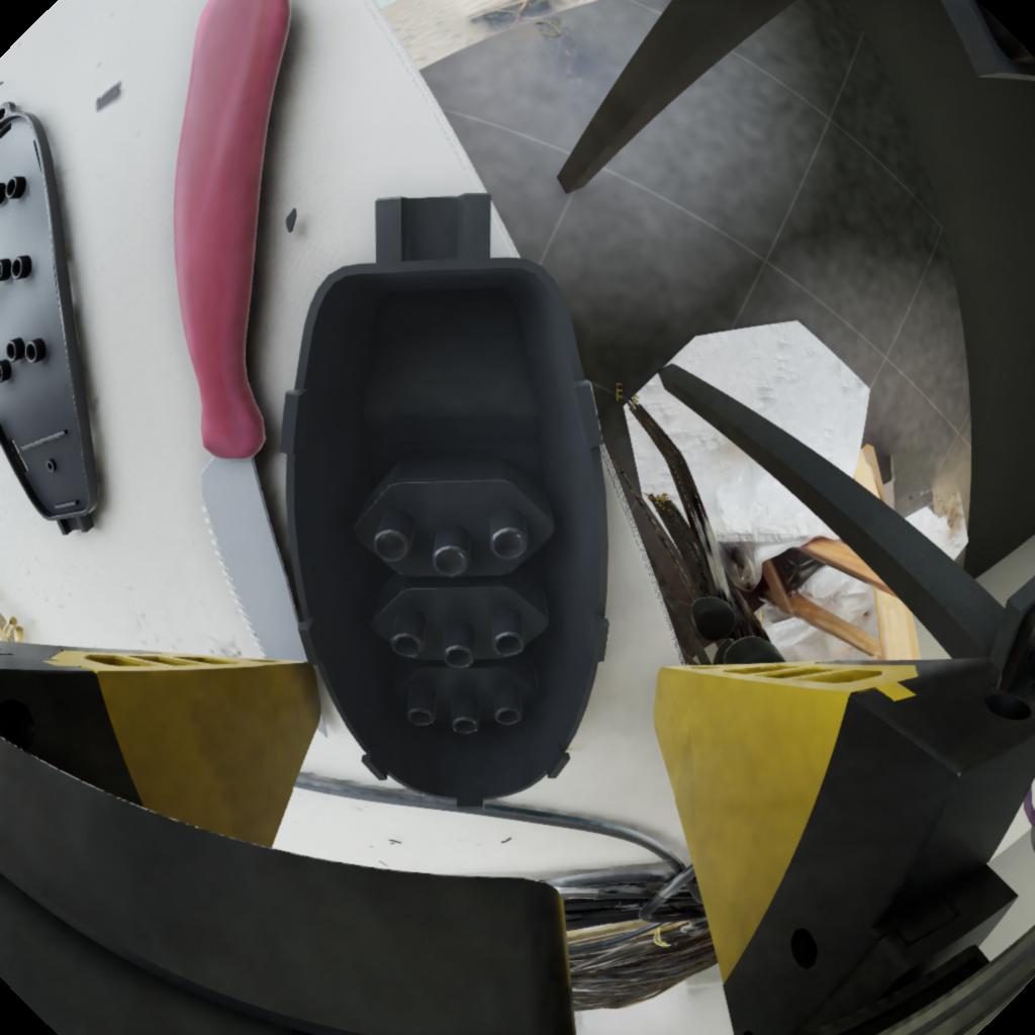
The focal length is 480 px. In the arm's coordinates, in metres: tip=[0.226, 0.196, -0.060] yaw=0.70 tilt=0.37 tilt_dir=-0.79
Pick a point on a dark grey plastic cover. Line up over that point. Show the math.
Dark grey plastic cover: at (477, 585)
Going straight down, the gripper lands at: (483, 655)
Error right in the image ≈ 0.000 m
Error up in the image ≈ 0.020 m
Image right, in the arm's axes = (cos(yaw), sin(yaw)) = (cos(0.70), sin(0.70)) = (0.765, 0.644)
Image up, in the arm's axes = (-sin(yaw), cos(yaw)) = (-0.644, 0.765)
Move = error right × image right + error up × image up = 0.000 × (0.765, 0.644) + 0.020 × (-0.644, 0.765) = (-0.013, 0.015) m
Goal = tip + move = (0.226, 0.196) + (-0.013, 0.015) = (0.213, 0.211) m
Length of the move = √((-0.013)² + 0.015²) = 0.01985 m
Lined up before the move (within 0.02 m)? 0.01985 < 0.02, so yes
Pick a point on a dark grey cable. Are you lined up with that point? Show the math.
Dark grey cable: at (392, 796)
Going straight down, the gripper lands at: (483, 655)
Error right in the image ≈ -0.041 m
Error up in the image ≈ -0.094 m
Image right, in the arm's axes = (cos(yaw), sin(yaw)) = (cos(0.70), sin(0.70)) = (0.765, 0.644)
Image up, in the arm's axes = (-sin(yaw), cos(yaw)) = (-0.644, 0.765)
Move = error right × image right + error up × image up = -0.041 × (0.765, 0.644) + (-0.094) × (-0.644, 0.765) = (0.029, -0.098) m
Goal = tip + move = (0.226, 0.196) + (0.029, -0.098) = (0.255, 0.098) m
Length of the move = √(0.029² + (-0.098)²) = 0.102 m
Lined up (within 0.02 m)? 0.102 ≥ 0.02, so no
